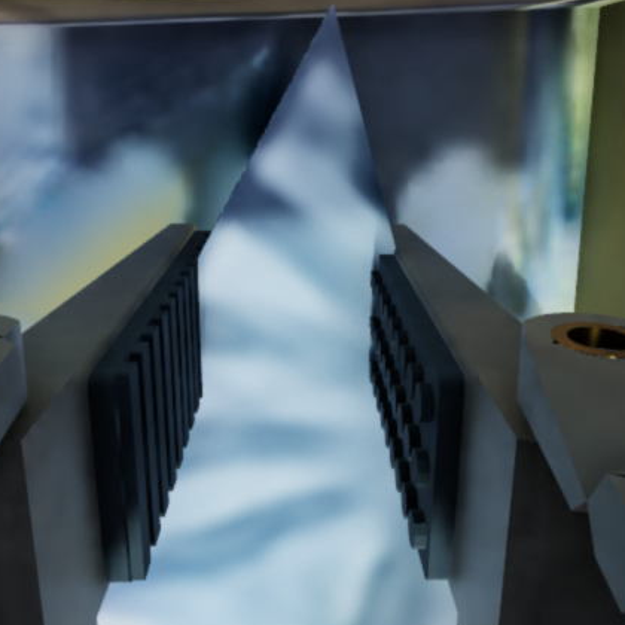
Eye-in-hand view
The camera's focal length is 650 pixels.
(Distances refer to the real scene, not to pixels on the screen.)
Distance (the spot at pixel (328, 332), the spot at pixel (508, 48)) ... 7.3 cm
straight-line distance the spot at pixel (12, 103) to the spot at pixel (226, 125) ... 4.2 cm
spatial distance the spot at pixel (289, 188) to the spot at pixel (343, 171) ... 0.7 cm
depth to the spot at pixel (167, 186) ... 13.0 cm
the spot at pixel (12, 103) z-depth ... 12.4 cm
